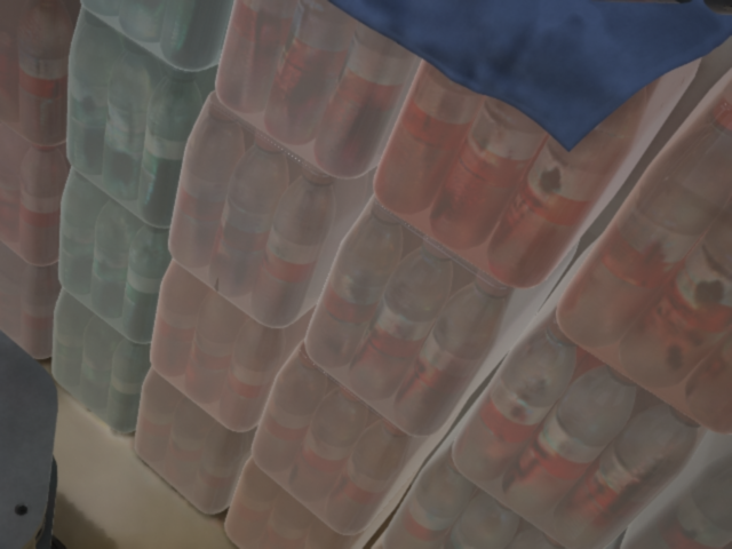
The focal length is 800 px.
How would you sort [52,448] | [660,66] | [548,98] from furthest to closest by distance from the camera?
[52,448], [548,98], [660,66]

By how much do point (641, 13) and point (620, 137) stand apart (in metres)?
0.09

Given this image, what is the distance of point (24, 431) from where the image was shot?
777mm

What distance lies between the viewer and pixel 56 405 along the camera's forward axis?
0.81 m

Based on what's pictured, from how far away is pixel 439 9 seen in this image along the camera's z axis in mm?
610

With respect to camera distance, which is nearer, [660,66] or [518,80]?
[660,66]

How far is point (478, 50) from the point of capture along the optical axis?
23.68 inches

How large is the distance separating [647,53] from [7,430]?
65.9cm

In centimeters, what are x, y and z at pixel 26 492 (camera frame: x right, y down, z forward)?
(-31.1, 20.0, 73.6)

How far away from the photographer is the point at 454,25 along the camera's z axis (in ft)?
1.99

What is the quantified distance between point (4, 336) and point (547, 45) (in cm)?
62.5

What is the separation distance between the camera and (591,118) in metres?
0.58

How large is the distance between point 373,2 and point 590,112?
0.19m

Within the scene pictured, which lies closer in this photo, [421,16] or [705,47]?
[705,47]

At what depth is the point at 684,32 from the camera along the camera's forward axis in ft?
1.88

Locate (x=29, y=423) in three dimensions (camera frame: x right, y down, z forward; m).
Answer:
(-0.330, 0.146, 0.784)

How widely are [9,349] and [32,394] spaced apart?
63 millimetres

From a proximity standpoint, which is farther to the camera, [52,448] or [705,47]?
[52,448]

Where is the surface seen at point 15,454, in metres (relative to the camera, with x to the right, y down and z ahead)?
(-0.332, 0.170, 0.758)

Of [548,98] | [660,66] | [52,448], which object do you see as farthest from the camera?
[52,448]

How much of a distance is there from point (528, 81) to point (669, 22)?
0.11 meters

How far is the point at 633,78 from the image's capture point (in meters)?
0.56

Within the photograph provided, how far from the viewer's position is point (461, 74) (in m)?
0.62
